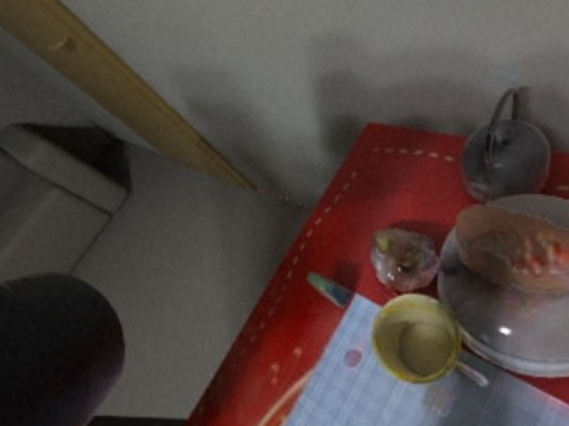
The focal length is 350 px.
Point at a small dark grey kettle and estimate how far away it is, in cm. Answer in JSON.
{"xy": [512, 163], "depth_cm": 46.8}
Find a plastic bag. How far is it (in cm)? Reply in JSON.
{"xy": [407, 251], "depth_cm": 50.3}
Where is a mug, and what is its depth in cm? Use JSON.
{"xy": [417, 355], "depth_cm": 47.9}
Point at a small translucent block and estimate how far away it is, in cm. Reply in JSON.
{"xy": [433, 401], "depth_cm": 43.8}
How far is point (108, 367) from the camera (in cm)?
15.5
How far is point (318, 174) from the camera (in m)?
1.225
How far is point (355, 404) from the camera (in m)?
0.488
